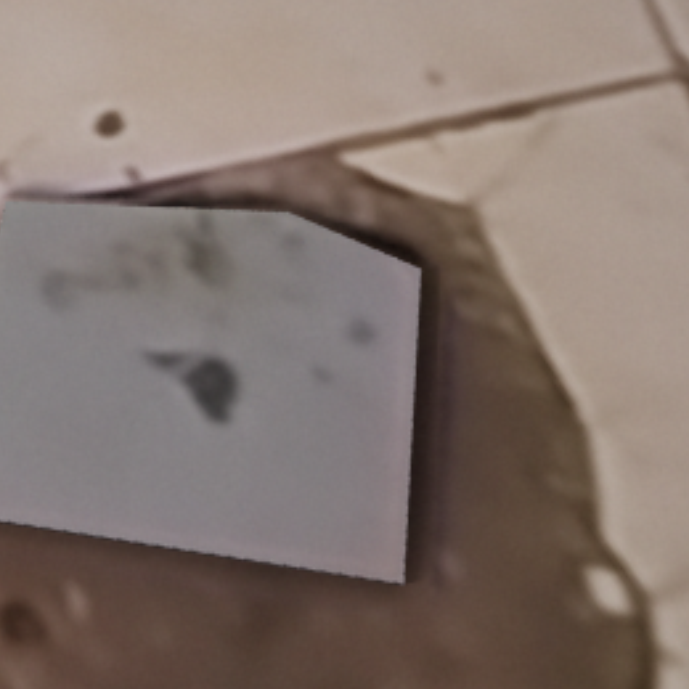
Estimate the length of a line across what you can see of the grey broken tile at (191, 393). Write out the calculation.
Physical size ~ 14.5 cm
Edge pixels: (167, 551), (221, 209)
Size in pixels = sqrt((221 - 167)**2 + (551 - 209)**2) = 346 px
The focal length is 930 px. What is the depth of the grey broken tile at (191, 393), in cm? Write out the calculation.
Depth = focal length * physical size / size in pixels = 930 * 14.5 / 346 = 39.0 cm
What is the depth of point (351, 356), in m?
0.381
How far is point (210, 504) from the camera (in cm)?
36.0
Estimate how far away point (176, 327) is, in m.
0.381
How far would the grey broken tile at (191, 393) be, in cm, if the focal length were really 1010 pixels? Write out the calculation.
Depth = focal length * physical size / size in pixels = 1010 * 14.5 / 346 = 42.3 cm
